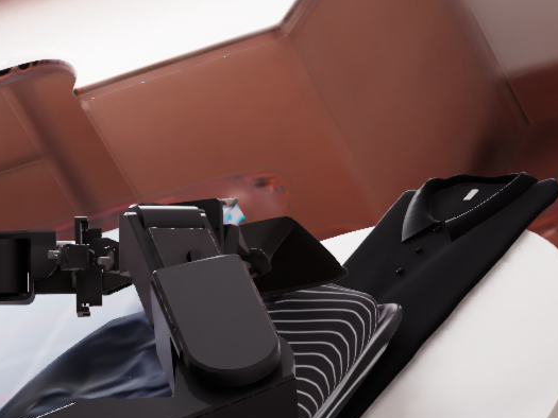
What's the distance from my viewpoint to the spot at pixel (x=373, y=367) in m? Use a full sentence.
Looking through the camera, the spot at pixel (x=373, y=367) is about 2.58 metres away.

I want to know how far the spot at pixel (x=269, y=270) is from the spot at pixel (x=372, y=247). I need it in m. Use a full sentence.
The 3D distance between the spot at pixel (x=269, y=270) and the spot at pixel (x=372, y=247) comes to 0.40 metres.

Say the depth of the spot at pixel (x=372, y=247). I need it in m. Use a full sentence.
The distance from the camera to the spot at pixel (x=372, y=247) comes out to 2.83 metres.

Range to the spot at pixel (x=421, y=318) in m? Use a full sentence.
Seen from the camera, the spot at pixel (x=421, y=318) lies at a depth of 2.62 metres.

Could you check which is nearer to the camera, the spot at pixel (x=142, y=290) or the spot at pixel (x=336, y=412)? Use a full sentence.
Between the spot at pixel (x=142, y=290) and the spot at pixel (x=336, y=412), the lens is nearest to the spot at pixel (x=142, y=290).

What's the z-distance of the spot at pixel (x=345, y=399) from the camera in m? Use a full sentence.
The estimated depth of the spot at pixel (x=345, y=399) from the camera is 2.52 metres.

